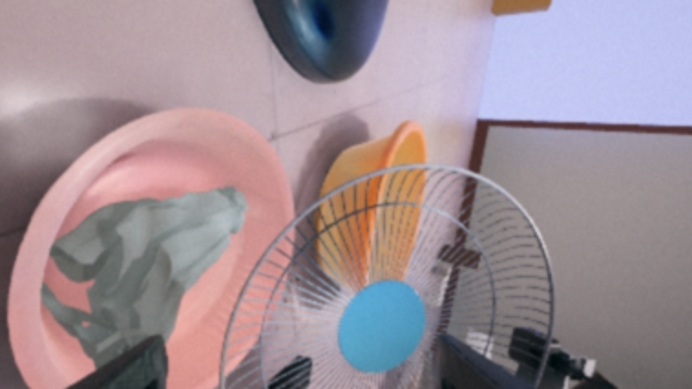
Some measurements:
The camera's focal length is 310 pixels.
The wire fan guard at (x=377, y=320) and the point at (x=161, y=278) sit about 22 cm from each other.
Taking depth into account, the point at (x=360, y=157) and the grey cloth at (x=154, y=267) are 42 cm apart.
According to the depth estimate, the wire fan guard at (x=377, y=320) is 33 cm from the camera.
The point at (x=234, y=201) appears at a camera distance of 32 cm.
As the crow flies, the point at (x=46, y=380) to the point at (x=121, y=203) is 12 cm.
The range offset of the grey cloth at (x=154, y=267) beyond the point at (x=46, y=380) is 7 cm.
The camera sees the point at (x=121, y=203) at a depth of 22 cm.
